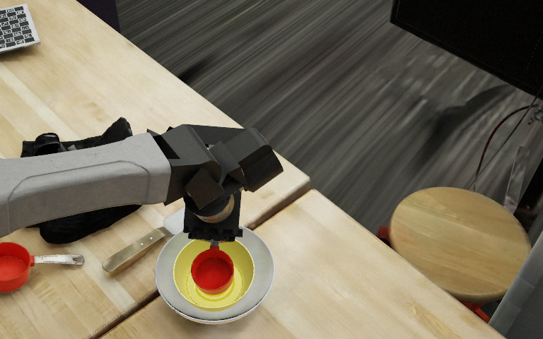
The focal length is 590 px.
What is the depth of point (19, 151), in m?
1.116
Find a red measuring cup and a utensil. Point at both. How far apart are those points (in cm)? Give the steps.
Red measuring cup: at (216, 277), depth: about 87.8 cm
Utensil: at (131, 251), depth: about 94.5 cm
Gap across the image: about 14.6 cm
Depth gap = 94.5 - 87.8 = 6.7 cm
Total distance = sqrt(gap across the image^2 + depth gap^2) = sqrt(14.6^2 + 6.7^2) = 16.1 cm
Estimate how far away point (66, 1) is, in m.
1.484
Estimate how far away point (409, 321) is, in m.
0.900
